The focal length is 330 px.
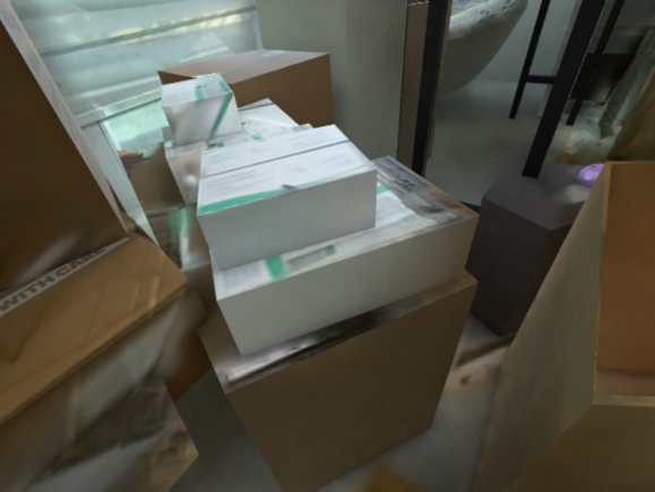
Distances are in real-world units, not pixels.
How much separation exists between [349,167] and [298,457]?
11.97 inches

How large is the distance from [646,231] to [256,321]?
413 mm

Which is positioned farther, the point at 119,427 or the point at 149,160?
the point at 149,160

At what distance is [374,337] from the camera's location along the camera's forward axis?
263mm

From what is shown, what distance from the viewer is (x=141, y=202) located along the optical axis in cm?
42.8

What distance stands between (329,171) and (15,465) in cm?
26.4

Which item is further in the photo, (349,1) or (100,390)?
(349,1)

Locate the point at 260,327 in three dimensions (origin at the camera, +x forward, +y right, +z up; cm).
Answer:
(23.0, -4.8, -5.8)

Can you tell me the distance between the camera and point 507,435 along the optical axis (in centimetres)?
32.5

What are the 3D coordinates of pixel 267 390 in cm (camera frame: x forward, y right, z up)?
(24.1, -4.5, -10.7)

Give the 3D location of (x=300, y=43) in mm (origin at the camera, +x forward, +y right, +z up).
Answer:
(634, -54, 393)

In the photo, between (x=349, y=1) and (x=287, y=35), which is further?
(x=287, y=35)

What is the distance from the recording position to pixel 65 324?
223mm

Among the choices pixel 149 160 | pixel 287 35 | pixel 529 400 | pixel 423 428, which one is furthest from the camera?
pixel 287 35

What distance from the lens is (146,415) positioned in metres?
0.236

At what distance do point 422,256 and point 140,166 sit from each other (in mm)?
479

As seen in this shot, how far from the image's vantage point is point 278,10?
2.026 ft

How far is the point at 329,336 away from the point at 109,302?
6.60 inches

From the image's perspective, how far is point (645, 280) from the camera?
0.406 meters

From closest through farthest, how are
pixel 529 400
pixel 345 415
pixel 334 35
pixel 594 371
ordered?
pixel 594 371 < pixel 529 400 < pixel 345 415 < pixel 334 35

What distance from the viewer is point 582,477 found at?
237 millimetres

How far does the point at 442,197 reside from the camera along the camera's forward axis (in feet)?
0.868
